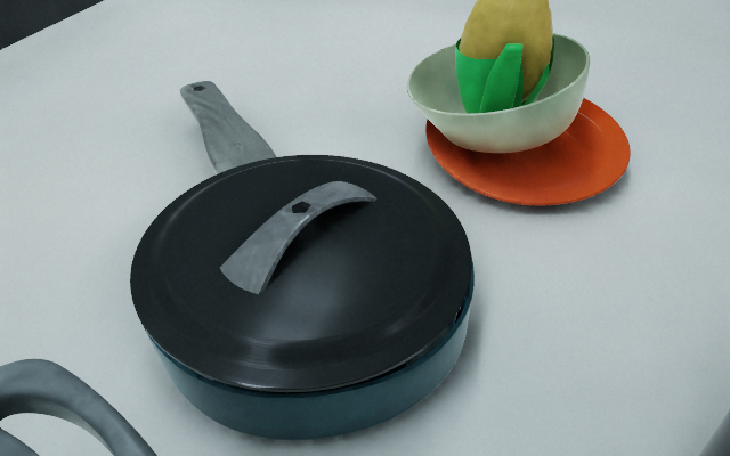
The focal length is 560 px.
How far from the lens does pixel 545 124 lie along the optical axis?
0.242 m

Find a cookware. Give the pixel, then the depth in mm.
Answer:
[244, 238], 182 mm

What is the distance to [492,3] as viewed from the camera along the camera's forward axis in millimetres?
239

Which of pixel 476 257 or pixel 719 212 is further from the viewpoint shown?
pixel 719 212

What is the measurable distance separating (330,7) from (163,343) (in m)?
0.360

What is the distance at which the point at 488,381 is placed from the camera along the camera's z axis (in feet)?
0.604

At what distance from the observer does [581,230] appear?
0.243 metres

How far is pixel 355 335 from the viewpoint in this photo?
0.155m

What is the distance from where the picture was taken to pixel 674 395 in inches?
7.14

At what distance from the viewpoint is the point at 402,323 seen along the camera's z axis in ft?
0.526

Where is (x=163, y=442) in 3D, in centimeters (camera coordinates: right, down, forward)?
(-6.0, 6.4, 16.6)

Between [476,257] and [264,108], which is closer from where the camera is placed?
[476,257]

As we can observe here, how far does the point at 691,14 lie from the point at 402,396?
439 mm

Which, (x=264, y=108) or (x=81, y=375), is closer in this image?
(x=81, y=375)

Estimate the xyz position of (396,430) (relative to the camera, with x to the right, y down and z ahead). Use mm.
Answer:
(10, 62, 170)

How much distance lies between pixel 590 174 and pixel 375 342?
0.520ft

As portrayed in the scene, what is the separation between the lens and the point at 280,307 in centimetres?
16.0

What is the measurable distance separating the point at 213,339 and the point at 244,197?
0.061 metres
